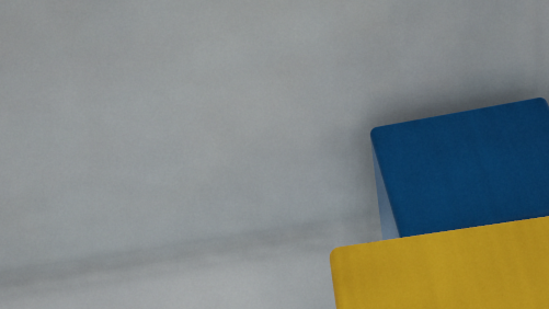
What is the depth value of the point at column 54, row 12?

23.6 cm

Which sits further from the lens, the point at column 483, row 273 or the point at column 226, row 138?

the point at column 226, row 138

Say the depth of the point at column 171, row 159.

25.1 cm

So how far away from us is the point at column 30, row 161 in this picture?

25.0 cm

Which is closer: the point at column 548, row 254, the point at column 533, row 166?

the point at column 548, row 254

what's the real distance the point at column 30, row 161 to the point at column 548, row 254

11.6 cm

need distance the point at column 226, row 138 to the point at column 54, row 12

3.7 cm

